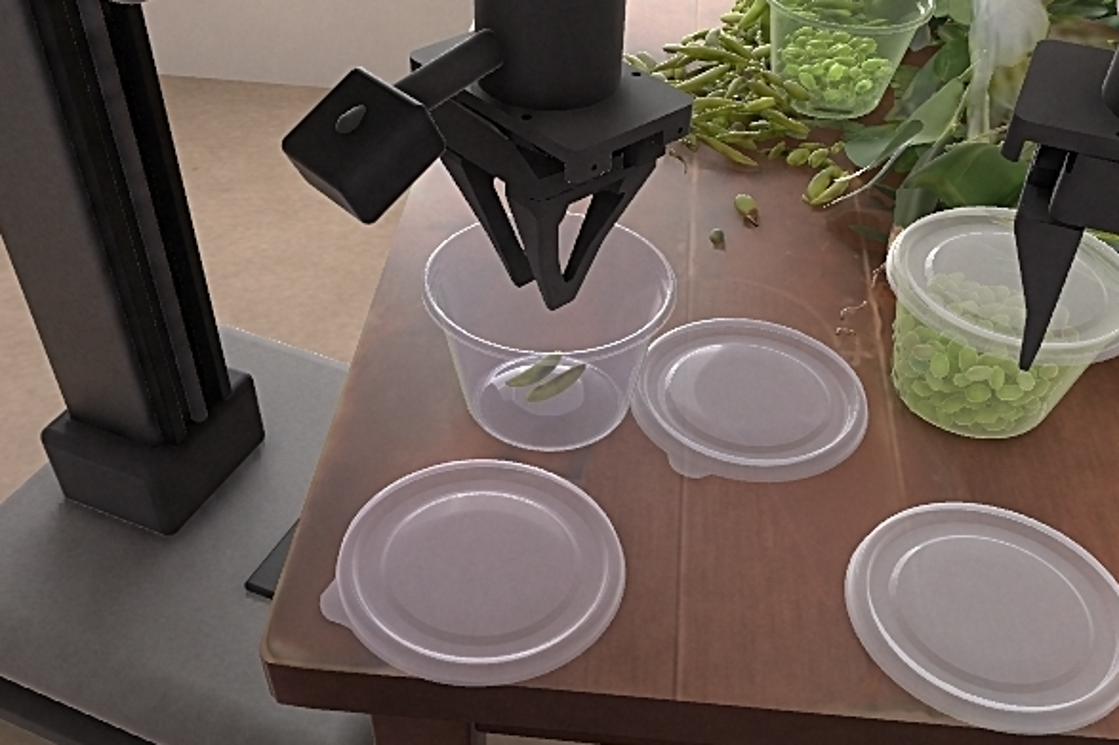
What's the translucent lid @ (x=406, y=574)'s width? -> 12.1 cm.
